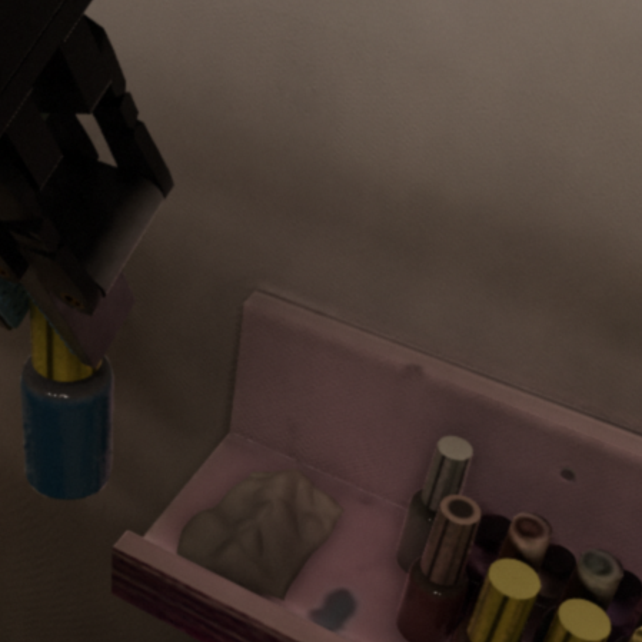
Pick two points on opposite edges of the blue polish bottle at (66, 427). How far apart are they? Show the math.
Physical size ≈ 2.8 cm
Edge pixels: (22, 427), (112, 427)
Apparent size = 112 - 22 = 90 px
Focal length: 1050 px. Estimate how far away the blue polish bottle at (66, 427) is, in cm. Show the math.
Depth = focal length · physical size / apparent size = 1050 · 2.8 / 90 = 32.7 cm
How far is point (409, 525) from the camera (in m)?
0.504
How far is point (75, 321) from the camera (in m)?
0.268
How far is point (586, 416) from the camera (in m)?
0.482
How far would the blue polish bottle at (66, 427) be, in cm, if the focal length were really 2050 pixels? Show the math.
Depth = focal length · physical size / apparent size = 2050 · 2.8 / 90 = 63.8 cm
